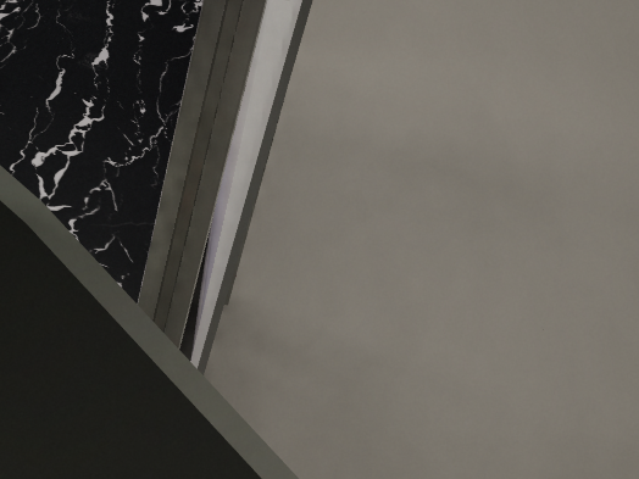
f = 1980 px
### Give the depth of the spot at (135, 171) relative to the camera. Use feet.
6.7 feet

### Any idea how far the spot at (104, 54) is from the spot at (28, 35) (feet)?
0.3 feet

### What's the length of the vector from the spot at (135, 171) to the spot at (133, 43) (feet)?
0.6 feet

### How far is the spot at (133, 43) from me, looking through this camera (feet)?
7.1 feet

### i need the depth for the spot at (161, 29)
Use feet.
7.2 feet

